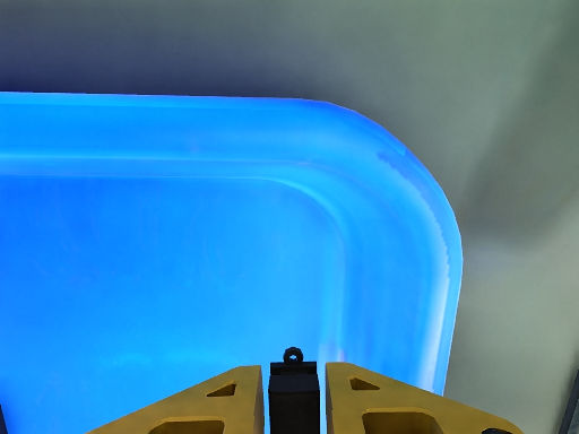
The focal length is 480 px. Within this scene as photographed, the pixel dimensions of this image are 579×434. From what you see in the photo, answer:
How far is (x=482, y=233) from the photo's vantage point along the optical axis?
6.19 inches

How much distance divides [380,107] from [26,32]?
10.2 cm

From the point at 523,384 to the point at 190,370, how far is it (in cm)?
12.5

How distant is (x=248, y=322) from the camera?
0.538ft

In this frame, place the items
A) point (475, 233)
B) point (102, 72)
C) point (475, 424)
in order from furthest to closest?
point (475, 233), point (102, 72), point (475, 424)

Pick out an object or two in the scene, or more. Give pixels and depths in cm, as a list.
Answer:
- black component [290, 415]: 8.6 cm

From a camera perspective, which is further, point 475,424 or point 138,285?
point 138,285

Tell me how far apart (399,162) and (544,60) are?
6.7cm

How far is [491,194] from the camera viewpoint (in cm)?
15.2

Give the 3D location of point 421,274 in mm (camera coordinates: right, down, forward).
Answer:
(32, 14, 117)

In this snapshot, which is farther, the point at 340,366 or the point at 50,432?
the point at 50,432

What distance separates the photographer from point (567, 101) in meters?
0.14

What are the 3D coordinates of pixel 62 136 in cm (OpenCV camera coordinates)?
(-4.8, -1.7, 10.1)

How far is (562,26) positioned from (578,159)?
0.04m

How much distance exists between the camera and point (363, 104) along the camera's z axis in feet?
0.46

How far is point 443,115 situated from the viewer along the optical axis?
5.62 inches

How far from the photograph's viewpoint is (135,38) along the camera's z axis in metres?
0.13

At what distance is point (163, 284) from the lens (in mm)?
158
